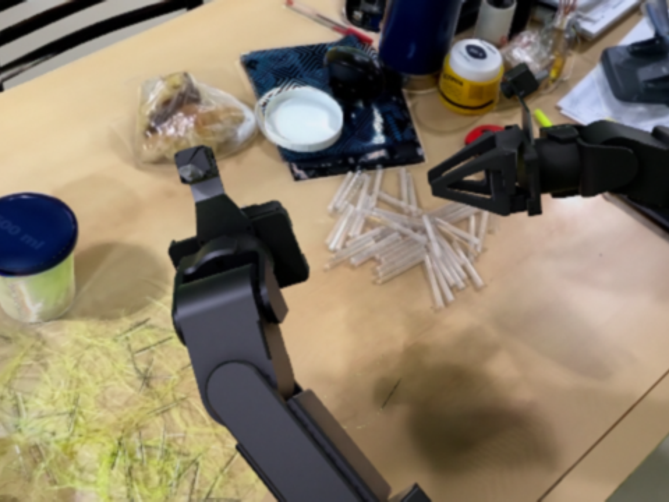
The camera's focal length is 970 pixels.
Query: Please determine how far apart the shallow white disc at (310, 122) and the black block at (640, 85) are.
Result: about 0.46 metres
Query: Find the distance between pixel (9, 409) and pixel (282, 361).
Result: about 0.37 metres
Query: For this image, determine the depth of pixel (142, 333).
Result: about 1.02 metres
Query: distance from camera to the black block at (640, 85)?
Result: about 1.31 metres
